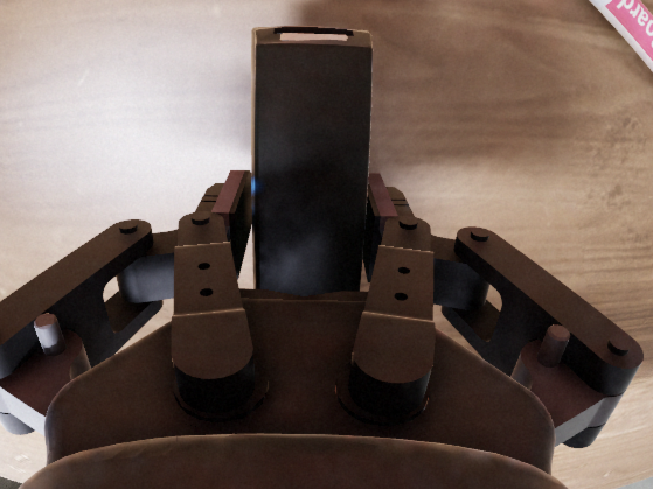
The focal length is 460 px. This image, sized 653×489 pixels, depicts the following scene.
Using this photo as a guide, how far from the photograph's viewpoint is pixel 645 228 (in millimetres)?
216

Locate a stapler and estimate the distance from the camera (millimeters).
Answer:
[332, 71], 107 millimeters

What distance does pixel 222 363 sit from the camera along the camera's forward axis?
62mm

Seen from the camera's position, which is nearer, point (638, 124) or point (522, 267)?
point (522, 267)

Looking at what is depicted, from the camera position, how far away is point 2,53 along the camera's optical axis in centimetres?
15.8

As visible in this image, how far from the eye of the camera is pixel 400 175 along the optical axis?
196mm

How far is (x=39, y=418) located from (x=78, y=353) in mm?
17

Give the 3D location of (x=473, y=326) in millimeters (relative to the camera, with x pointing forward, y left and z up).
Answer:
(113, -38, -21)

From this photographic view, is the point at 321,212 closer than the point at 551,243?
Yes

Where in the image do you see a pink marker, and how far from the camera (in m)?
[646,40], 0.152 m

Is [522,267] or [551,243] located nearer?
[522,267]

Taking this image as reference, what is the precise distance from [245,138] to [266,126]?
8.0 centimetres

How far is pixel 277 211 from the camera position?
116 mm

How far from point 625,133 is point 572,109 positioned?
1.46 inches

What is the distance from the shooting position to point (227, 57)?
16.9 centimetres

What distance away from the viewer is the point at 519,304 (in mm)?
94

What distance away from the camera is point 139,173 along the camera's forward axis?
0.625ft

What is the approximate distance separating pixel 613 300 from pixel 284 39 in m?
0.244

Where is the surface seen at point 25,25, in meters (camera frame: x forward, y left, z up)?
(0.154, 0.133, 0.095)
